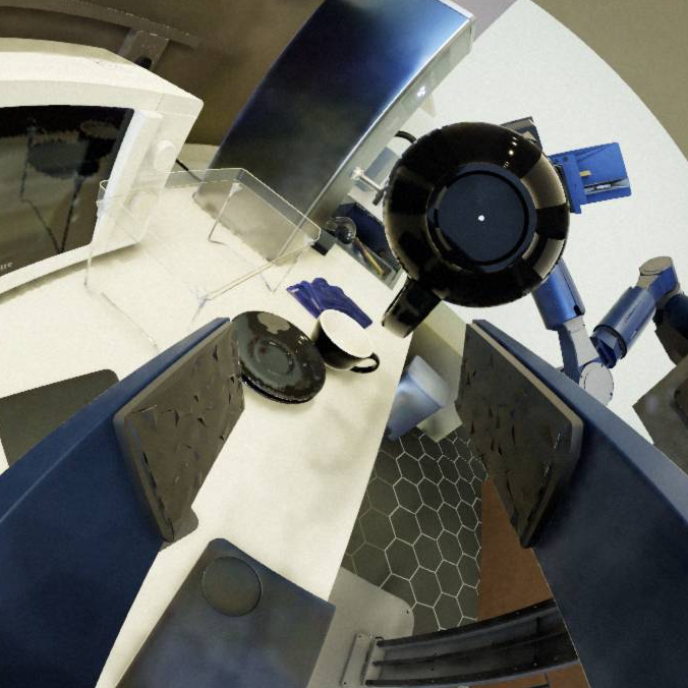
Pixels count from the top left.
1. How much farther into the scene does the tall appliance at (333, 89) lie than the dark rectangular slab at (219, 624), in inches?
approximately 12.0 inches
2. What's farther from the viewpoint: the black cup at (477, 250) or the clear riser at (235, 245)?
the clear riser
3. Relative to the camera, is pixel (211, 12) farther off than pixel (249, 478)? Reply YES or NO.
YES
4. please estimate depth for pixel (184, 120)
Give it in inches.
approximately 14.0 inches
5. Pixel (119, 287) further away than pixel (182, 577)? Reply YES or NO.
YES
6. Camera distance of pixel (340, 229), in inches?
approximately 47.5 inches
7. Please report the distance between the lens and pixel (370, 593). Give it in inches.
approximately 33.2 inches
